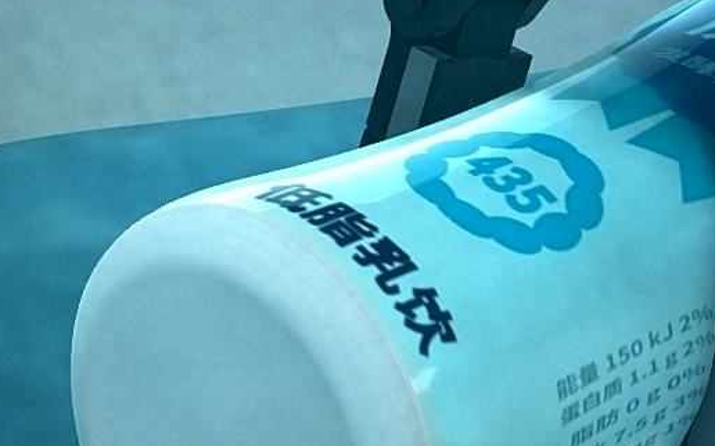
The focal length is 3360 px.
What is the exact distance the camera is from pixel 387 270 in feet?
1.40

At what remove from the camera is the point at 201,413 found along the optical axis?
44.3 centimetres

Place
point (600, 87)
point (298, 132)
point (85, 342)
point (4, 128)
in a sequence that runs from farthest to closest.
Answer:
point (4, 128), point (298, 132), point (600, 87), point (85, 342)

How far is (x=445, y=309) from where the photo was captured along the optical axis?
42.7cm

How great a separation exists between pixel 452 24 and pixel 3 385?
300mm

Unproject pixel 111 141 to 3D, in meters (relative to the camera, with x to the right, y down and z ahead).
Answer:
(-0.065, -0.021, 0.880)

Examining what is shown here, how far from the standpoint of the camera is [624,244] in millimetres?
456

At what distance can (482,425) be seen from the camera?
427 mm

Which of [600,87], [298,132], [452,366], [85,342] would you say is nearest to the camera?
[452,366]

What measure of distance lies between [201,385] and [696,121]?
8.6 cm

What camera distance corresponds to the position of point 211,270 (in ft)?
1.41

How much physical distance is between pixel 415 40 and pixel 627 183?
5.2 cm

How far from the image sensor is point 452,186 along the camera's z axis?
17.59 inches

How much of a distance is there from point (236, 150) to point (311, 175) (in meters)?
0.44

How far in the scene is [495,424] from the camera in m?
0.43

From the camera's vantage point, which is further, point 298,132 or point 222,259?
point 298,132

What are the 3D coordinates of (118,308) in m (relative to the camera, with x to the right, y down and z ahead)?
(-0.032, 0.011, 0.445)

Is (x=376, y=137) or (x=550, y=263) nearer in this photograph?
(x=550, y=263)

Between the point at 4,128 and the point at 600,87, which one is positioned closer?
the point at 600,87

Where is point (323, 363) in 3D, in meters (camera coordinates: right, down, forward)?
(-0.004, 0.018, 0.421)

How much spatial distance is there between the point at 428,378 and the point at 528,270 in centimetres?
2.8

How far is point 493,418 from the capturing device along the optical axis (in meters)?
0.43

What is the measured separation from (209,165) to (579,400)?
0.44m
